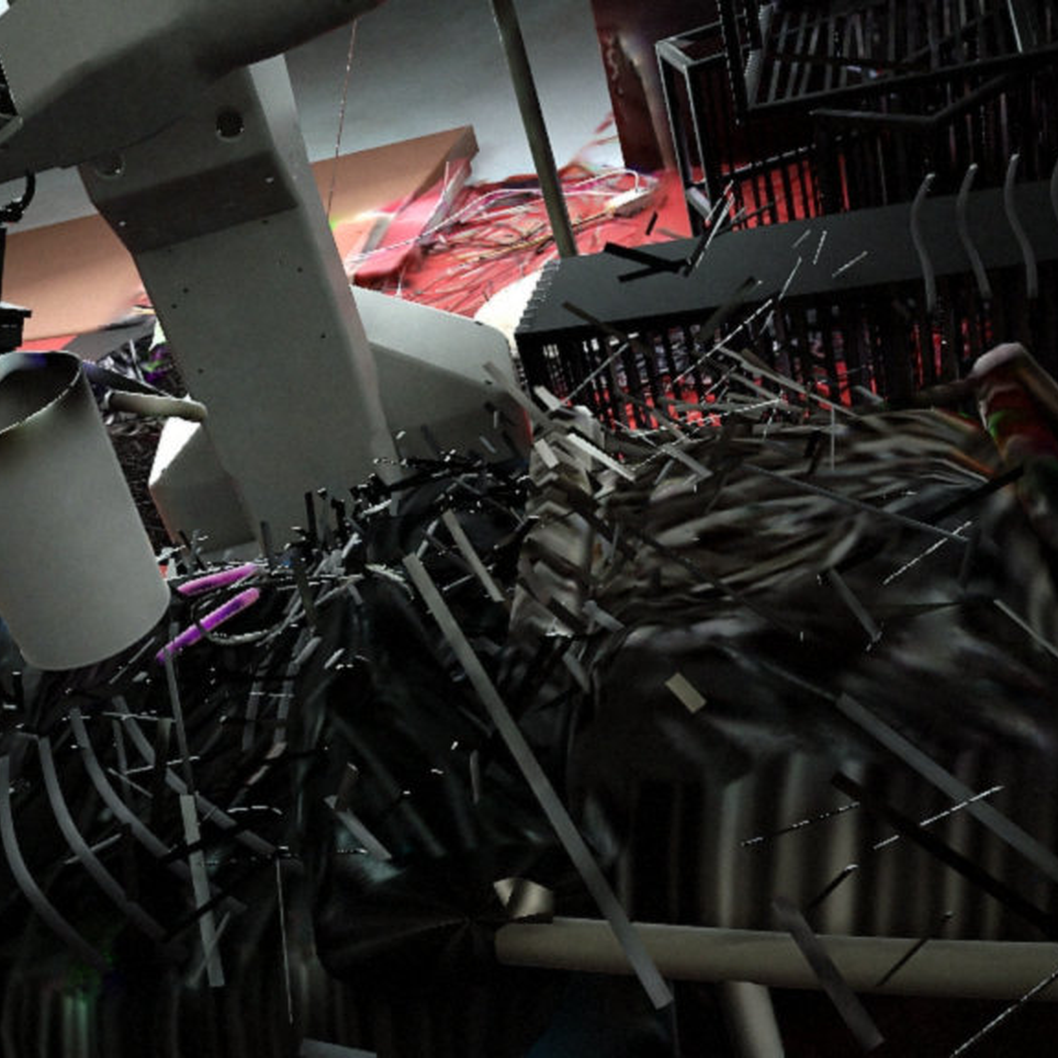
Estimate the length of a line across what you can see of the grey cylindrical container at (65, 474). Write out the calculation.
True span ~ 21.7 cm
Edge pixels: (7, 354), (163, 613)
Apparent span = sqrt((163 - 7)**2 + (613 - 354)**2) = 302 px
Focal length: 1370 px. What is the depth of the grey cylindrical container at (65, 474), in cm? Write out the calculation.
Distance = focal length * true span / apparent span = 1370 * 21.7 / 302 = 98.4 cm
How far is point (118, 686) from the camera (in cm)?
107.9
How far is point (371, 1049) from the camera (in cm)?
69.3
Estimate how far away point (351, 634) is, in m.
0.880
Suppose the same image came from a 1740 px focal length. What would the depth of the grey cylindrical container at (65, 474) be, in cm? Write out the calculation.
Distance = focal length * true span / apparent span = 1740 * 21.7 / 302 = 125.0 cm
